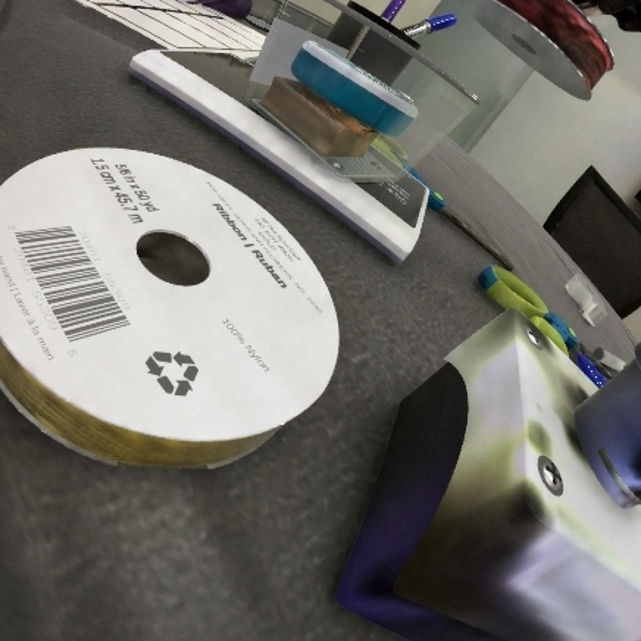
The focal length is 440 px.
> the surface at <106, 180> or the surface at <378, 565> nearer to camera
the surface at <378, 565>
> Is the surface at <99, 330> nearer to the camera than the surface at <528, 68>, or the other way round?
the surface at <99, 330>
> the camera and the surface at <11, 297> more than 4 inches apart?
no
